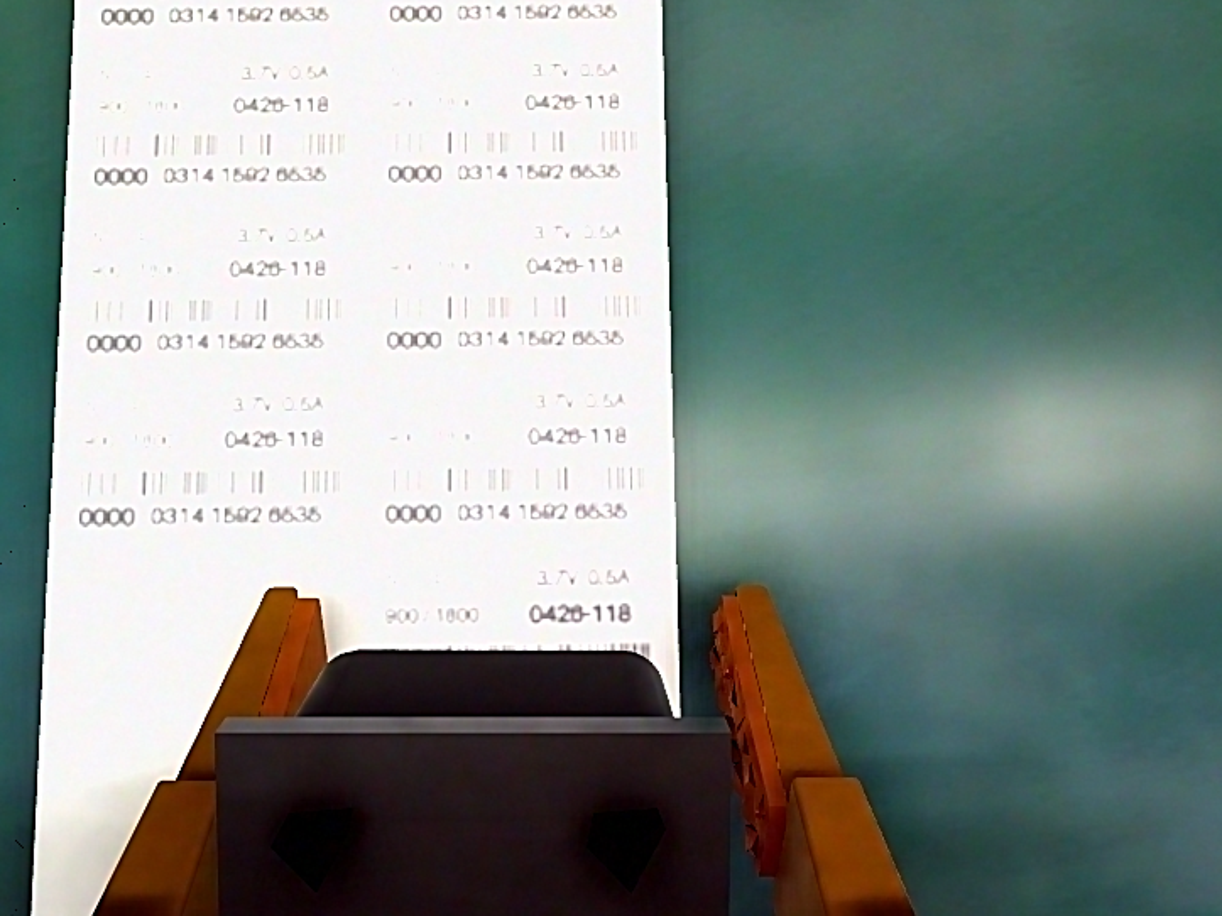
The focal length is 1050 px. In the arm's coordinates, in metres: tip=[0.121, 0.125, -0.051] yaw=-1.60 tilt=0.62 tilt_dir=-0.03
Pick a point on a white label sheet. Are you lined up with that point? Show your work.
White label sheet: pixel (139, 643)
Going straight down, the gripper lands at: (519, 617)
Gap right in the picture ≈ -0.058 m
Gap up in the picture ≈ -0.005 m
Picture right, in the arm's axes = (cos(yaw), sin(yaw)) = (cos(-1.60), sin(-1.60)) = (-0.029, -1.000)
Picture up, in the arm's axes = (-sin(yaw), cos(yaw)) = (1.000, -0.029)
Move = gap right × picture right + gap up × picture up = -0.058 × (-0.029, -1.000) + (-0.005) × (1.000, -0.029) = (-0.003, 0.058) m
Target = tip + move = (0.121, 0.125) + (-0.003, 0.058) = (0.118, 0.183) m
Length of the move = √((-0.003)² + 0.058²) = 0.058 m
Lined up (within 0.02 m)? 0.058 ≥ 0.02, so no
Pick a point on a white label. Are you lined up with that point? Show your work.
White label: pixel (176, 453)
Going straight down, the gripper lands at: (519, 617)
Gap right in the picture ≈ -0.054 m
Gap up in the picture ≈ 0.024 m
Picture right, in the arm's axes = (cos(yaw), sin(yaw)) = (cos(-1.60), sin(-1.60)) = (-0.029, -1.000)
Picture up, in the arm's axes = (-sin(yaw), cos(yaw)) = (1.000, -0.029)
Move = gap right × picture right + gap up × picture up = -0.054 × (-0.029, -1.000) + 0.024 × (1.000, -0.029) = (0.026, 0.053) m
Target = tip + move = (0.121, 0.125) + (0.026, 0.053) = (0.147, 0.178) m
Length of the move = √(0.026² + 0.053²) = 0.059 m
Lined up (within 0.02 m)? 0.059 ≥ 0.02, so no
